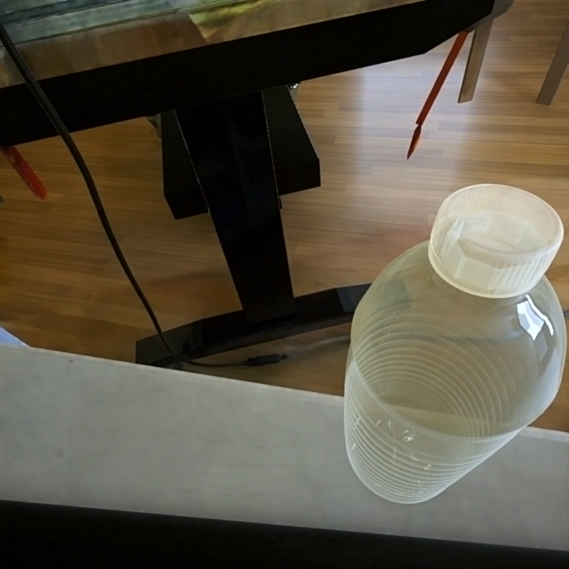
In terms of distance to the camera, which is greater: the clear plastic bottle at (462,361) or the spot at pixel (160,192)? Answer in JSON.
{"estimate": "spot at pixel (160,192)"}
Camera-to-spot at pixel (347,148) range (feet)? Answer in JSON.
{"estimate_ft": 4.8}
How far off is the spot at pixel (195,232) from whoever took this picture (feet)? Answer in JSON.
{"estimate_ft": 4.2}
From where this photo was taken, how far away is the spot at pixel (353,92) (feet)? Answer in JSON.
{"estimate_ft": 5.5}
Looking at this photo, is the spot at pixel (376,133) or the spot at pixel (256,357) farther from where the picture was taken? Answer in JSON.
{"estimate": "spot at pixel (376,133)"}
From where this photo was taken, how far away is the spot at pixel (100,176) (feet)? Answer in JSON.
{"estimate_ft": 5.0}
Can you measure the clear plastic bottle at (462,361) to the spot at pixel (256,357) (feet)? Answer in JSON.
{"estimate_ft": 2.9}
